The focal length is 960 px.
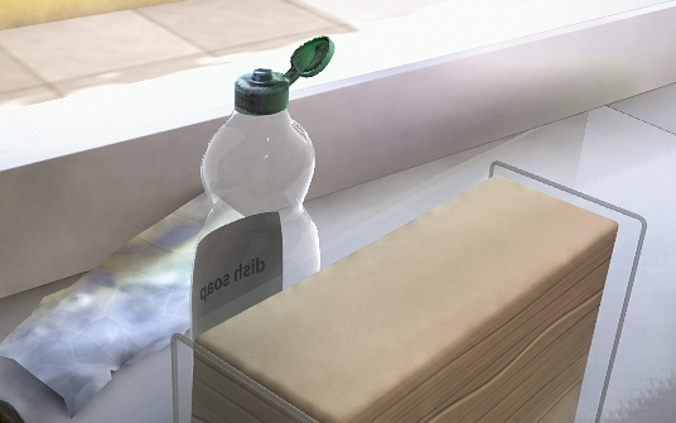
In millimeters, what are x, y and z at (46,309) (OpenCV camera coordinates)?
(-193, 65, 636)

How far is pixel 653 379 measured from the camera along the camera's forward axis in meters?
0.66

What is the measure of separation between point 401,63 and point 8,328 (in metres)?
0.42

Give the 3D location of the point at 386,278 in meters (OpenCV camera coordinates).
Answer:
(0.022, 0.030, 0.435)

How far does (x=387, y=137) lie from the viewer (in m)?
0.89

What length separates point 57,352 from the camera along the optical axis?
0.62 metres

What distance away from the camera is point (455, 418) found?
425mm

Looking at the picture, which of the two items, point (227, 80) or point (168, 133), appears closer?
point (168, 133)

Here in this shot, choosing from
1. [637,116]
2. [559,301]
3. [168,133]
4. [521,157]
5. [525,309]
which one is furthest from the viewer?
[637,116]

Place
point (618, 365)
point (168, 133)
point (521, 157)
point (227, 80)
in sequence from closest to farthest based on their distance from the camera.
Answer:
point (618, 365) < point (168, 133) < point (227, 80) < point (521, 157)

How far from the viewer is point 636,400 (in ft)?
2.10

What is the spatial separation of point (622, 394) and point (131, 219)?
0.39 m

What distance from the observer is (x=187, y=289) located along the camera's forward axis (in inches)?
27.72

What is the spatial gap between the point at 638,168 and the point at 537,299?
1.831 feet

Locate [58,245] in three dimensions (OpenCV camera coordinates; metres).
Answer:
(-0.209, 0.025, 0.719)

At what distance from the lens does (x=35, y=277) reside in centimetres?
71.8

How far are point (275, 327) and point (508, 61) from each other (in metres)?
0.63

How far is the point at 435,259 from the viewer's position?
45.1 cm

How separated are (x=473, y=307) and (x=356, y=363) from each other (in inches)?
2.65

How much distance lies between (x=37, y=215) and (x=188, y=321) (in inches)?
5.29

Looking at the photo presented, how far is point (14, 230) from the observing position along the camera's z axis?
69.1cm

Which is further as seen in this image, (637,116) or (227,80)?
(637,116)
